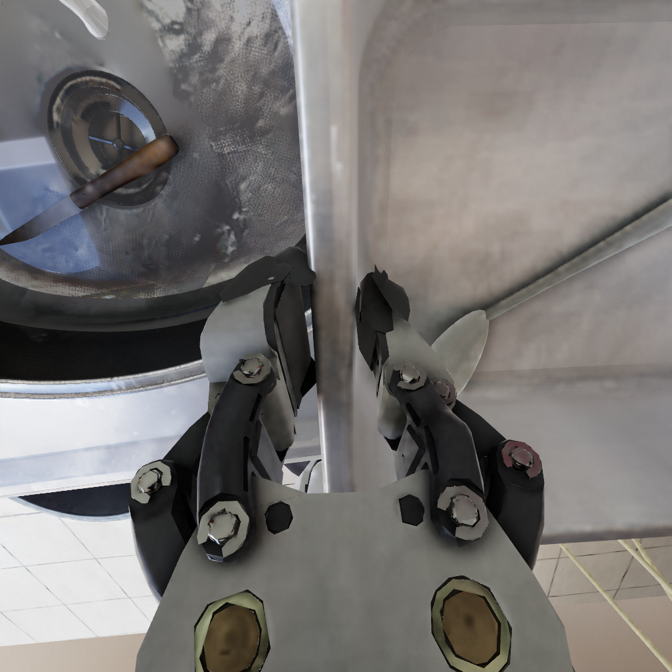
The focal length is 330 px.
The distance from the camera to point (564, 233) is 18.6 centimeters.
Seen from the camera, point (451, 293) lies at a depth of 20.0 centimeters.
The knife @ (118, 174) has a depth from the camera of 27.8 centimeters.
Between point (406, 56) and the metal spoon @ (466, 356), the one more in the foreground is point (406, 56).
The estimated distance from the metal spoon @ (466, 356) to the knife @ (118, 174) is 31.7 centimeters.
